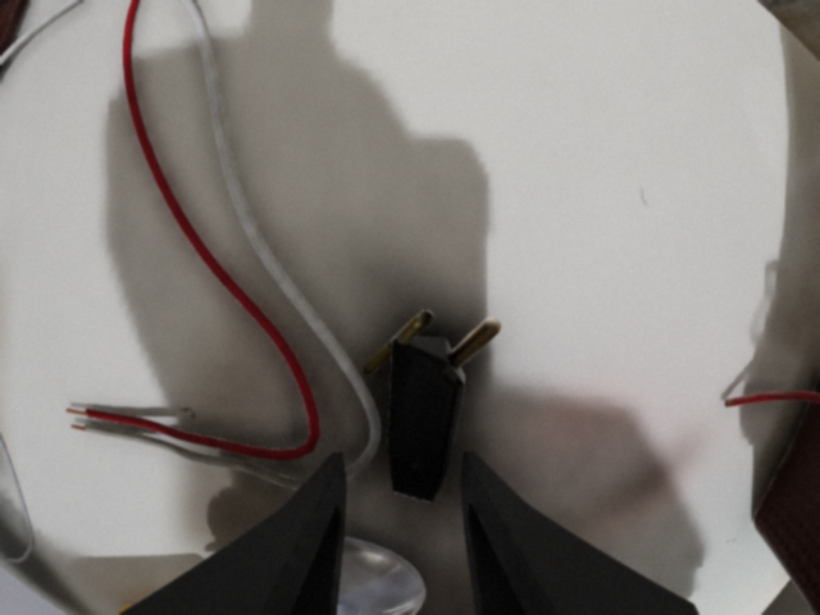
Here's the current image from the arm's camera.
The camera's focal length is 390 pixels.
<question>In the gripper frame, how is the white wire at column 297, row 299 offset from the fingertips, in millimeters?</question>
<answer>You'd move 29 millimeters to the left, 43 millimeters up and 21 millimeters forward.</answer>
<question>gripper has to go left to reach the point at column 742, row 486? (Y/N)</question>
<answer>N</answer>
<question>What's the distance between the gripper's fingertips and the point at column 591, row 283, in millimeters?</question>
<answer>I'd put it at 79 millimeters.</answer>
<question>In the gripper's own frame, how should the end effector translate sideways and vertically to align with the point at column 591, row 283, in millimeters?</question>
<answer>Aligning the claw with the point at column 591, row 283 in the tool frame takes 58 millimeters to the right and 46 millimeters up.</answer>
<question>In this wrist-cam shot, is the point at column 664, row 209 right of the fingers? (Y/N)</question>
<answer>Y</answer>
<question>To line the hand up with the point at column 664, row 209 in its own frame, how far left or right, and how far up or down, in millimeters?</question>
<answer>To center the point at column 664, row 209 on the tool axis, the gripper moves 86 millimeters to the right and 71 millimeters up.</answer>
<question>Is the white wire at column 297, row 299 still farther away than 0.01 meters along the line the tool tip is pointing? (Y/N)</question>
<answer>Y</answer>
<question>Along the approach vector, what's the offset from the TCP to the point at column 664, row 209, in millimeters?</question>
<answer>Estimated 30 millimeters.</answer>
